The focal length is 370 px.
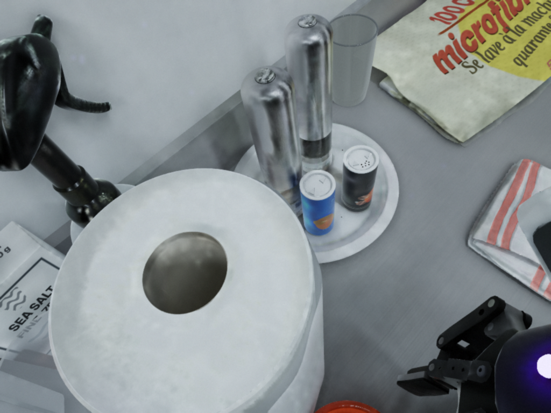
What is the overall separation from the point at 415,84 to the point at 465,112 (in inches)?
3.43

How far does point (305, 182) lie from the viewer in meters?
0.419

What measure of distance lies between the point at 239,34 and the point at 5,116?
0.292m

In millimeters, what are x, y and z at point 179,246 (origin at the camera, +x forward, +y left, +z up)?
(194, 50, -21)

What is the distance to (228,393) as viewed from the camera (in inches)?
5.69

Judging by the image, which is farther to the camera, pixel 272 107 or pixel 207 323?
pixel 272 107

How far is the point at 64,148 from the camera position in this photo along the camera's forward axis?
37.0 cm

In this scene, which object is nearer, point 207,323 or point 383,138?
point 207,323

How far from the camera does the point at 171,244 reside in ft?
0.622

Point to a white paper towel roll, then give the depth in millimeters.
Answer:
(155, 262), 187 millimeters

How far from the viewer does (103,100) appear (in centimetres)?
37.0

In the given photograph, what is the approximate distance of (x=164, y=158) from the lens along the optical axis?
45.4cm

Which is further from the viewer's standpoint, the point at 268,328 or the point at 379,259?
the point at 379,259

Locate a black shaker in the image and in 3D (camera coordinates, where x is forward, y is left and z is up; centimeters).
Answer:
(362, 161), at (42.4, -10.0, 5.2)

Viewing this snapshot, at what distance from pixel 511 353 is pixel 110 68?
15.11 inches

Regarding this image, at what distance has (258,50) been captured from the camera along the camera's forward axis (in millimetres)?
484

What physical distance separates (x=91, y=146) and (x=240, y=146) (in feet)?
0.690

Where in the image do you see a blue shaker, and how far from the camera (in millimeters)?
(322,223), 452 millimeters

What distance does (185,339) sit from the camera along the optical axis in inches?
6.19

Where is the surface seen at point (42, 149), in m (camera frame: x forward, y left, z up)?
(0.263, 0.166, 0.041)
